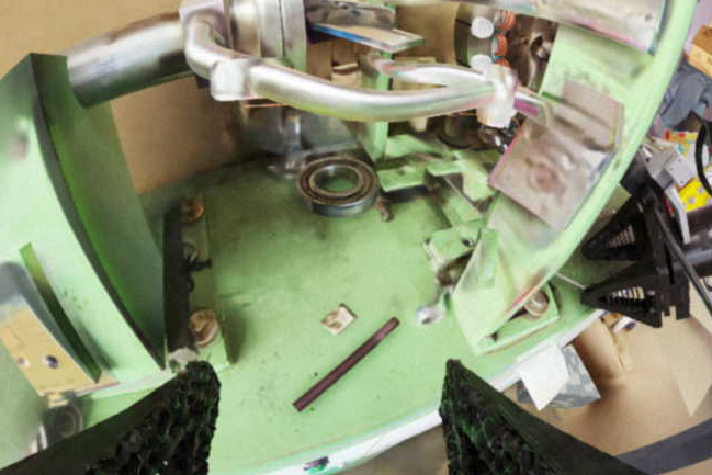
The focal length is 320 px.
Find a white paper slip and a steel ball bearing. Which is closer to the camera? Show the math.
White paper slip: at (553, 371), depth ≈ 22.3 cm
Steel ball bearing: at (342, 167), depth ≈ 31.6 cm
Depths: 22.3 < 31.6
Closer to the camera: white paper slip
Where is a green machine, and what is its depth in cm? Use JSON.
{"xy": [586, 121], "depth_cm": 8.6}
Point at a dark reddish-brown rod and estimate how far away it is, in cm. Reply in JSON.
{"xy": [386, 331], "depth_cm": 21.9}
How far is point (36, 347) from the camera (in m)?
0.112
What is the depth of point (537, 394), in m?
0.215
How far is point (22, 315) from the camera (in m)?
0.101
